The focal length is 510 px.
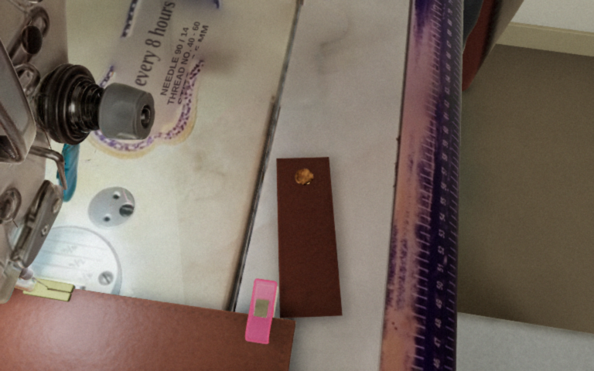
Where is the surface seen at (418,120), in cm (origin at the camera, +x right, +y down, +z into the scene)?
(7.2, -3.9, 30.5)

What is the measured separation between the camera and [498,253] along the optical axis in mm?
1058

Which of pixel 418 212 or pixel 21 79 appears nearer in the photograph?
pixel 21 79

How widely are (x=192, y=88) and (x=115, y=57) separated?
0.182ft

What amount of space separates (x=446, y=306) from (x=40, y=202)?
0.662 feet

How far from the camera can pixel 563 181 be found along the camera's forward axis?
1136mm

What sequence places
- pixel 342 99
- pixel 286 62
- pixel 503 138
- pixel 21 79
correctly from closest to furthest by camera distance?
pixel 21 79
pixel 342 99
pixel 286 62
pixel 503 138

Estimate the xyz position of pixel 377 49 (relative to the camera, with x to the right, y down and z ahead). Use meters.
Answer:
(0.051, -0.088, 0.327)

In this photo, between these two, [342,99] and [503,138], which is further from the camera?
[503,138]

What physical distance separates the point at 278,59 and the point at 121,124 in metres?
0.185

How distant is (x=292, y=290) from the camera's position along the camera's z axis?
0.254 meters

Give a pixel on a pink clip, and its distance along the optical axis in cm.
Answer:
(268, 293), 23.6 cm

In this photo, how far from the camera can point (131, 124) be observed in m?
0.150

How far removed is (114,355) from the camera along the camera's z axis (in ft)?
0.765

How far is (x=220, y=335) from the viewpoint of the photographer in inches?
9.29

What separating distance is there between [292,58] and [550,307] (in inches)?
35.85

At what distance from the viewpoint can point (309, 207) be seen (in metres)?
0.274

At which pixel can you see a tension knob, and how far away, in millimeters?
[111,121], 149 millimeters

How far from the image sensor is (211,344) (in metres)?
0.234
